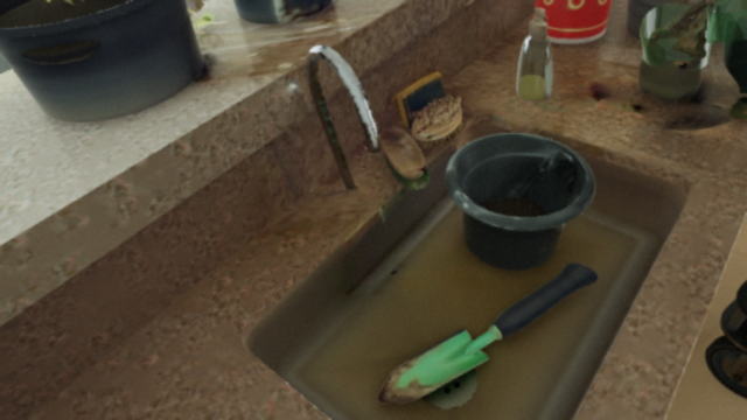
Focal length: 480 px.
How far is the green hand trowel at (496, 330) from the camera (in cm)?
64.8
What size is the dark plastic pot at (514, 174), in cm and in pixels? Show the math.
Real size ≈ 19.2 cm
Opposite edges: (462, 217), (592, 175)
Size in pixels = √((592 - 462)² + (217 - 175)²) = 137 px
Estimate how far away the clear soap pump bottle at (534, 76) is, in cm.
82.8
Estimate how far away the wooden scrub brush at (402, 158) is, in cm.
76.5
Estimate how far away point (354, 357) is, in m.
0.664
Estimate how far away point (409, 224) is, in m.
0.821
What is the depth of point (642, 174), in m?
0.732
